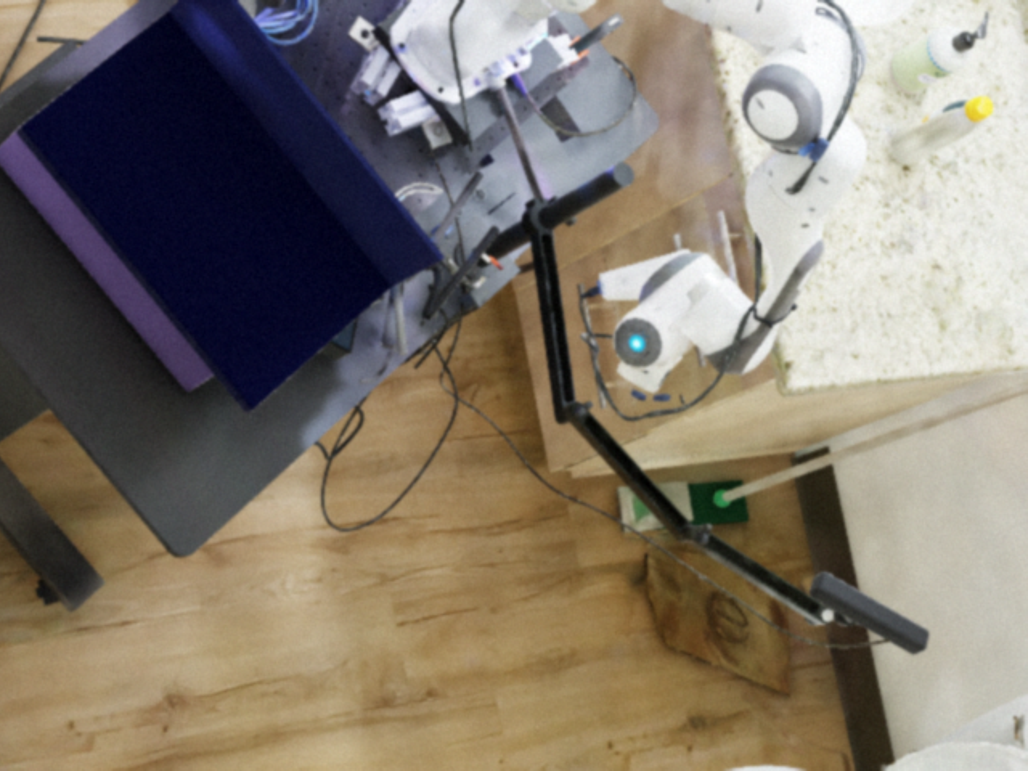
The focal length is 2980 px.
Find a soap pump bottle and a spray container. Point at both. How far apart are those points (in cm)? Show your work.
Soap pump bottle: pixel (929, 53), depth ≈ 426.9 cm
Spray container: pixel (927, 138), depth ≈ 425.2 cm
Offset across the image ≈ 12.3 cm
Depth offset = 426.9 - 425.2 = 1.7 cm
Straight-line distance = √(offset across the image² + depth offset²) = √(12.3² + 1.7²) = 12.4 cm
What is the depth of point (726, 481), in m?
5.060
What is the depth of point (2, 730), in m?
4.416
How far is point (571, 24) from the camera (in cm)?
427.0
